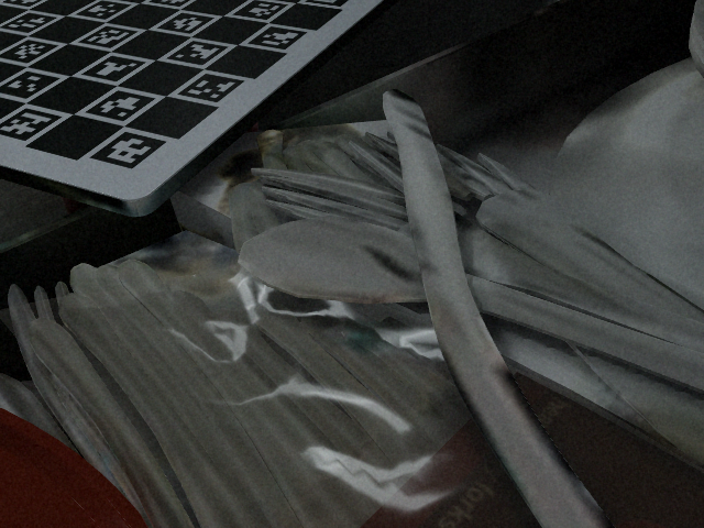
How far away does the point at x=328, y=231 sit from the point where this was shot?
A) 4.2 cm
B) 8.8 cm
C) 18.4 cm

C

How far away does the pale grey spoon located at x=290, y=248 sit from the point where this was shot?
A) 18.4 cm
B) 36.9 cm
C) 149.1 cm
D) 74.2 cm

A

How far away does the pale grey utensil located at x=484, y=370 sit from the point where this was shot?
A) 7.7 cm
B) 27.6 cm
C) 14.6 cm

C

How far away does the point at x=63, y=6 sit from the point where this was shot?
A) 66.0 cm
B) 30.9 cm
C) 141.0 cm

B

How far away does the point at x=86, y=267 sit from the point where this was shot?
A) 13.4 cm
B) 9.1 cm
C) 19.8 cm

C

How far away does the point at x=609, y=263 sit from the point where this was shot?
A) 11.9 cm
B) 17.0 cm

B

Can you estimate how far the pale grey spoon located at x=290, y=248 is from the pale grey utensil located at x=484, y=370?
A) 10.4 cm
B) 5.9 cm

B

Please give distance of the point at x=328, y=231 from the point at x=142, y=132.
A) 7.5 cm
B) 2.9 cm
C) 4.7 cm

A

